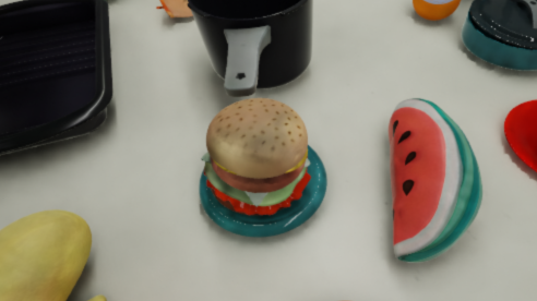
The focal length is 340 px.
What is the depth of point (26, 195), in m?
0.265
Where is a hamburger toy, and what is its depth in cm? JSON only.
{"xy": [246, 152], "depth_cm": 20.2}
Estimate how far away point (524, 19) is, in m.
0.348
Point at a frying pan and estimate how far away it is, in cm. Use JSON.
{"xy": [510, 58], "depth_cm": 34.4}
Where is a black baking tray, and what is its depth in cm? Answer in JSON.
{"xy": [61, 56], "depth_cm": 37.3}
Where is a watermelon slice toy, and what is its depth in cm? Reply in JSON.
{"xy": [425, 130], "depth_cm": 24.4}
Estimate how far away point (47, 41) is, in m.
0.391
